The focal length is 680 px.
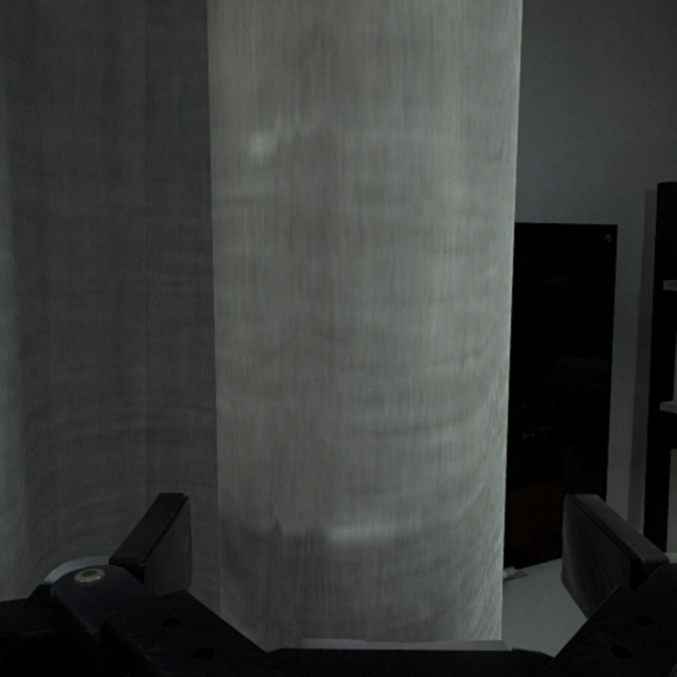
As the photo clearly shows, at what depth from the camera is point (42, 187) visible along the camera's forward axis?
22.3cm

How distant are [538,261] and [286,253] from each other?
1.648 meters

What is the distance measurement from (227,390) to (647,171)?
6.392 feet

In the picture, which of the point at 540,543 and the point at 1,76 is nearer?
the point at 1,76

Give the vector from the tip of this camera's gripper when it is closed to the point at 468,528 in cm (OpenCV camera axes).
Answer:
(2.2, 0.2, -0.5)

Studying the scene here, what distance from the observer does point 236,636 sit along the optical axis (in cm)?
8.7

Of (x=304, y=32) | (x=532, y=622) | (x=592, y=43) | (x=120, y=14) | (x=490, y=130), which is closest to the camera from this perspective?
(x=304, y=32)

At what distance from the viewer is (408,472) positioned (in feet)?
0.483

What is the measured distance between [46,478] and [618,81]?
1880mm

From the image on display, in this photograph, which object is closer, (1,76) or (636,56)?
(1,76)

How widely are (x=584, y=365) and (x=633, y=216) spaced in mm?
427

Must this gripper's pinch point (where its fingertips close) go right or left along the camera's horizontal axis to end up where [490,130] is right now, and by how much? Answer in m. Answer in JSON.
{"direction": "right", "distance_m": 0.025}

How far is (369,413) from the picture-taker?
5.60 inches

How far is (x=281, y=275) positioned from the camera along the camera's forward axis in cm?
14.0

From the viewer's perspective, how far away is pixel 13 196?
7.83 inches

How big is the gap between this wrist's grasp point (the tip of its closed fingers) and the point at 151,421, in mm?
119

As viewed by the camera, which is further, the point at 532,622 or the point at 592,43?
the point at 532,622

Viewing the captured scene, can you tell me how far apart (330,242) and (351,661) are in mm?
77

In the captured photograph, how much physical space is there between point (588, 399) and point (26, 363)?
179.7cm

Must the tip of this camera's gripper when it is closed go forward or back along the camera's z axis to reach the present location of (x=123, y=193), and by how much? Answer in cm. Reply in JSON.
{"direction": "forward", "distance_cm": 7.5}

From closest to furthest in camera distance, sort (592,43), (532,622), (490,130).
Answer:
(490,130)
(592,43)
(532,622)

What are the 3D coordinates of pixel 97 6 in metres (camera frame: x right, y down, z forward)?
(-0.083, -0.115, 0.235)

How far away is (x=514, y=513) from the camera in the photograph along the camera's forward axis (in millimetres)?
1749

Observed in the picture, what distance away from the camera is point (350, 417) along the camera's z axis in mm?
142

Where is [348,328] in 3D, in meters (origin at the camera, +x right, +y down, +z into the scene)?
(0.002, -0.002, 0.139)

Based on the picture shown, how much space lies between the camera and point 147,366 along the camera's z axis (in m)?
0.255

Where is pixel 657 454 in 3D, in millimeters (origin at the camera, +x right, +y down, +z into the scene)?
(866, 315, 1850)
